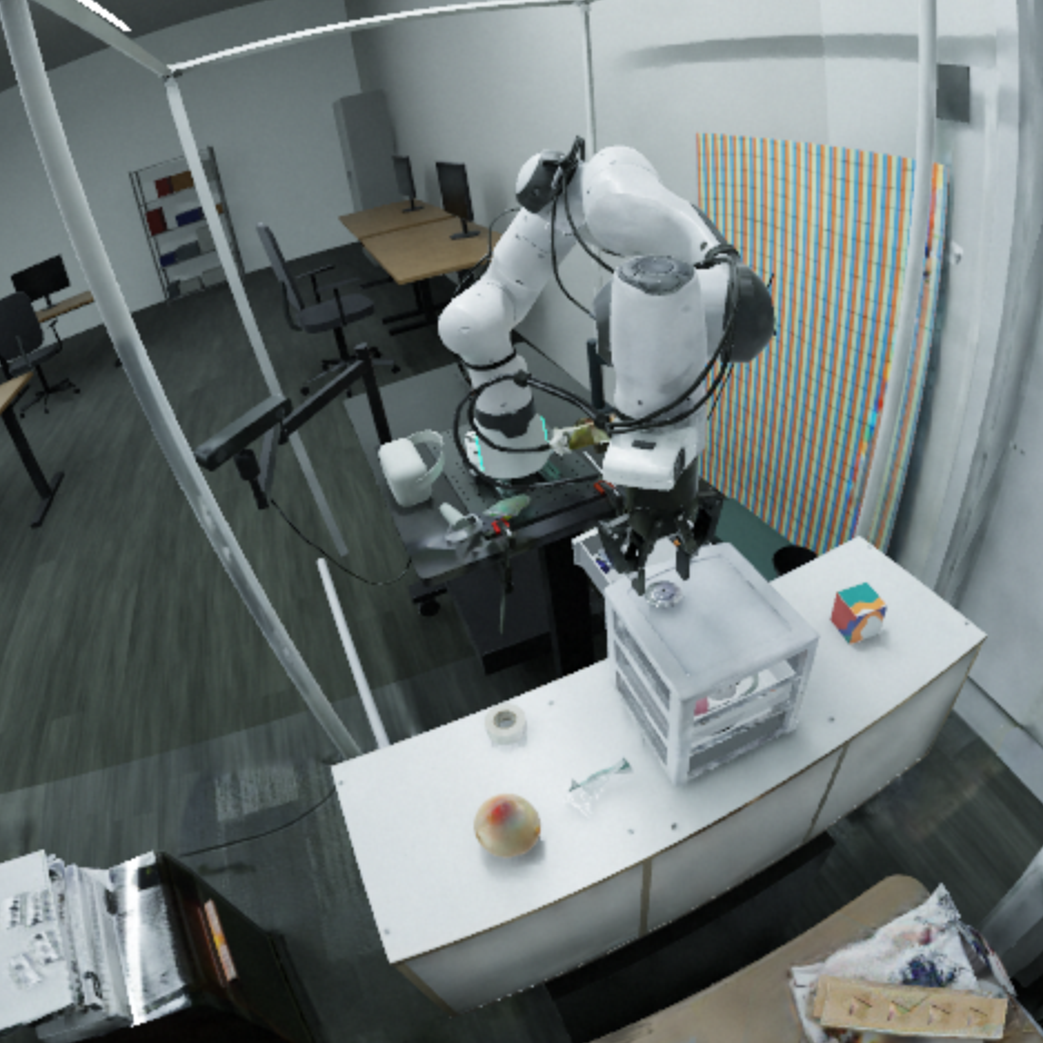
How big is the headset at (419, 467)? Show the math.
Actual size ~ 12.7 cm
Opposite edges: (387, 479), (444, 458)
Size in the image = sqrt((444 - 387)**2 + (479 - 458)**2) = 61 px
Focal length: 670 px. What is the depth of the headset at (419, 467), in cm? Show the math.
Depth = focal length * actual size / size in the image = 670 * 12.7 / 61 = 139.5 cm
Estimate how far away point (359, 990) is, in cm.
122.4
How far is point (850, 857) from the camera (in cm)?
131.3
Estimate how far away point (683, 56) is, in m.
1.753
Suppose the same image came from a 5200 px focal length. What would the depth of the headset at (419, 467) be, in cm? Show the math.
Depth = focal length * actual size / size in the image = 5200 * 12.7 / 61 = 1082.6 cm
